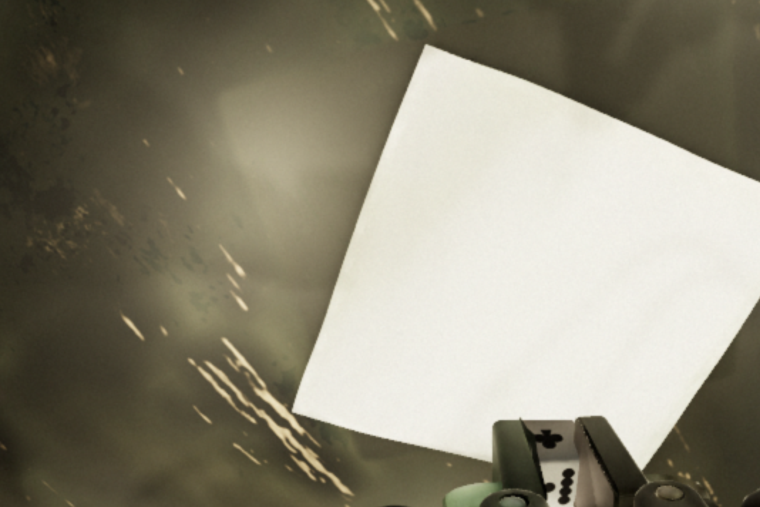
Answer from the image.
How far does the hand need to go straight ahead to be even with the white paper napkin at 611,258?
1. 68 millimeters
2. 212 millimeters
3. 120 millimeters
3.
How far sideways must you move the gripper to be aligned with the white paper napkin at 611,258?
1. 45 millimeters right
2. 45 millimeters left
1.
